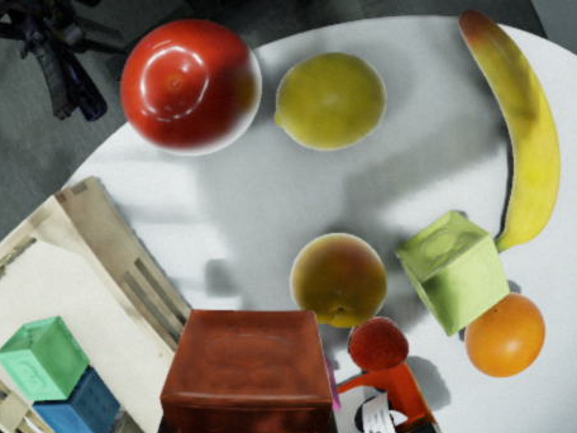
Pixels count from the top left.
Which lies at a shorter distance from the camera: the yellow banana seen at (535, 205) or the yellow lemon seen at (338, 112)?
I'd say the yellow lemon.
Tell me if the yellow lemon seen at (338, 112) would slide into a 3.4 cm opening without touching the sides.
Nope
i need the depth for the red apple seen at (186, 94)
It's roughly 14.6 cm from the lens.
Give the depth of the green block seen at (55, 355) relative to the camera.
Somewhere near 23.7 cm.
